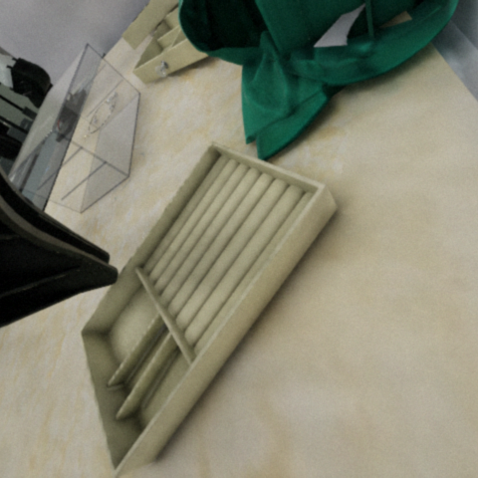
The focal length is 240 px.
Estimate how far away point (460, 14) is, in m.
0.171
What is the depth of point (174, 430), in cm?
17.4
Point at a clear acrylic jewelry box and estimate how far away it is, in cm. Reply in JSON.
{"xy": [48, 163], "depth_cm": 33.5}
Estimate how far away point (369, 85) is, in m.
0.193
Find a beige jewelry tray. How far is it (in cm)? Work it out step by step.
Position in the image: (226, 265)
Endpoints: (98, 416), (279, 167)
Apparent size = √((279 - 98)² + (416 - 167)²) = 308 px
Physical size ≈ 23.4 cm
Distance = focal length · physical size / apparent size = 240 · 23.4 / 308 = 18.2 cm
